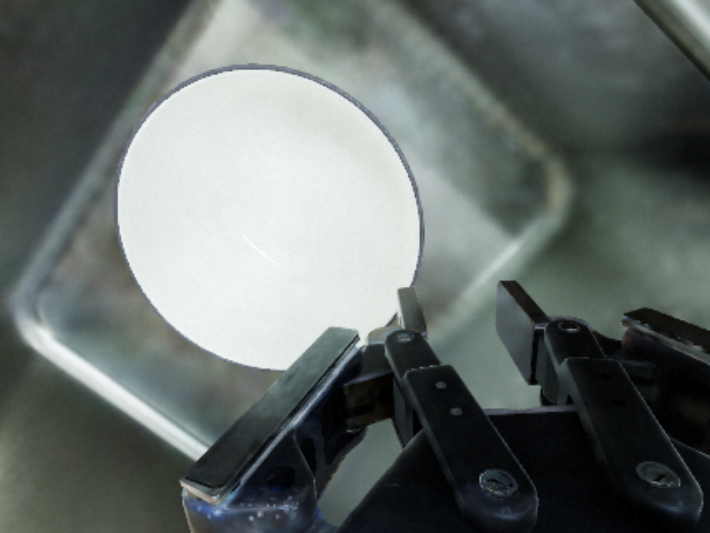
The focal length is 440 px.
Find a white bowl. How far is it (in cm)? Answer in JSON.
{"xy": [209, 238], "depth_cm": 27.6}
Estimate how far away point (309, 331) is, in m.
0.27
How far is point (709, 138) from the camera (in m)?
0.13
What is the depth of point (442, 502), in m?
0.08
